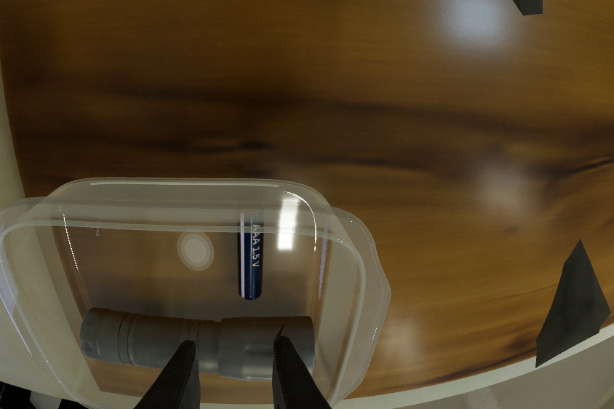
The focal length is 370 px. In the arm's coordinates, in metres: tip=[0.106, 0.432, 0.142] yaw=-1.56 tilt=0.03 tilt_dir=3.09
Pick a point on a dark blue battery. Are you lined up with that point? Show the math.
Dark blue battery: at (253, 290)
Going straight down, the gripper lands at: (239, 251)
Gap right in the picture ≈ 0.005 m
Gap up in the picture ≈ -0.019 m
Picture right, in the arm's axes = (cos(yaw), sin(yaw)) = (cos(-1.56), sin(-1.56)) = (0.011, -1.000)
Picture up, in the arm's axes = (-sin(yaw), cos(yaw)) = (1.000, 0.011)
Move = gap right × picture right + gap up × picture up = 0.005 × (0.011, -1.000) + (-0.019) × (1.000, 0.011) = (-0.019, -0.005) m
Target = tip + move = (0.106, 0.432) + (-0.019, -0.005) = (0.087, 0.427) m
Length of the move = √((-0.019)² + (-0.005)²) = 0.01965 m
Lined up (within 0.02 m)? 0.01965 < 0.02, so yes
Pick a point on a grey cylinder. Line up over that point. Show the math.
Grey cylinder: at (91, 331)
Going straight down, the gripper lands at: (239, 251)
Gap right in the picture ≈ -0.069 m
Gap up in the picture ≈ -0.040 m
Picture right, in the arm's axes = (cos(yaw), sin(yaw)) = (cos(-1.56), sin(-1.56)) = (0.011, -1.000)
Picture up, in the arm's axes = (-sin(yaw), cos(yaw)) = (1.000, 0.011)
Move = gap right × picture right + gap up × picture up = -0.069 × (0.011, -1.000) + (-0.040) × (1.000, 0.011) = (-0.041, 0.069) m
Target = tip + move = (0.106, 0.432) + (-0.041, 0.069) = (0.065, 0.501) m
Length of the move = √((-0.041)² + 0.069²) = 0.080 m
Lined up before the move (within 0.02 m)? 0.080 ≥ 0.02, so no
